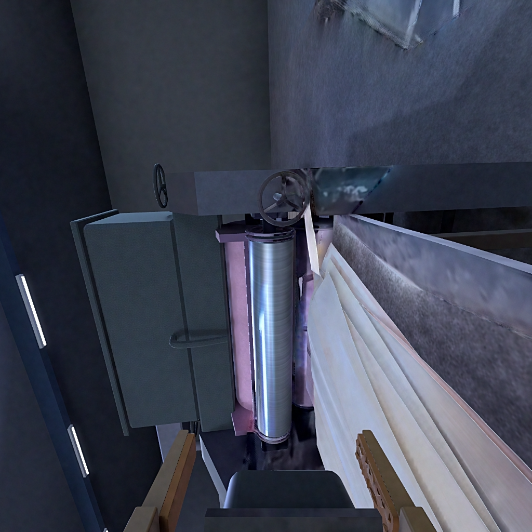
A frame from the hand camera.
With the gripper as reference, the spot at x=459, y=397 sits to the right.
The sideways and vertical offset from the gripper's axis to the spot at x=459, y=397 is 282 millimetres right and 166 millimetres down.
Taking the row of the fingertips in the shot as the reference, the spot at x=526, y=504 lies below it.
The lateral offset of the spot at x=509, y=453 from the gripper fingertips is 285 millimetres right.
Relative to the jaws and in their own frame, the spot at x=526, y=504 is 284 millimetres right, 214 millimetres down and 138 millimetres forward.
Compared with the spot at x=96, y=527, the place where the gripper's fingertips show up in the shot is higher.
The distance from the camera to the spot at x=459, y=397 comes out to 403 millimetres.
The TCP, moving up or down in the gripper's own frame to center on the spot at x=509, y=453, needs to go 177 millimetres down.
